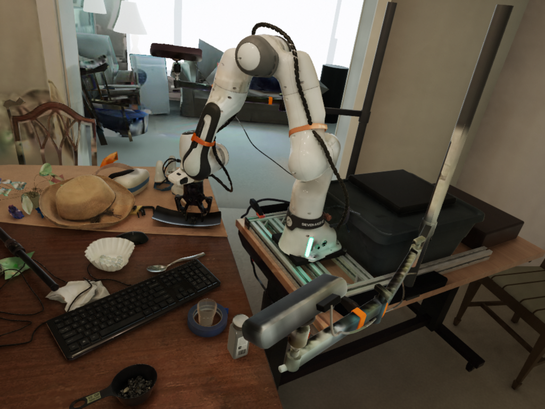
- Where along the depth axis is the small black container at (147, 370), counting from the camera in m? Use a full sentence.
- The range from the camera to the small black container at (147, 370) is 0.84m.
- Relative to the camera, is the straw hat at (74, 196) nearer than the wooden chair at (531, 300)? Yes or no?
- yes
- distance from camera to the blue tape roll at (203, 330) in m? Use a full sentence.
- The blue tape roll at (203, 330) is at a depth of 0.96m.
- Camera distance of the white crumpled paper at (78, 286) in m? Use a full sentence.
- The white crumpled paper at (78, 286) sits 1.04m from the camera.
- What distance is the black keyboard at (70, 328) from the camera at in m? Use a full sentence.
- Relative to the camera, the black keyboard at (70, 328) sits at a depth of 0.91m.
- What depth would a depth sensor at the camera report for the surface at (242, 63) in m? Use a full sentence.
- The surface at (242, 63) has a depth from the camera of 0.99m.
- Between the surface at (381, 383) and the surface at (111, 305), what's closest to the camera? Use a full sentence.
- Between the surface at (381, 383) and the surface at (111, 305), the one closer to the camera is the surface at (111, 305).
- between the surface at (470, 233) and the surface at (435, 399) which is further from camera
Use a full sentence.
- Between the surface at (435, 399) and the surface at (470, 233), the one that lies farther from the camera is the surface at (435, 399).
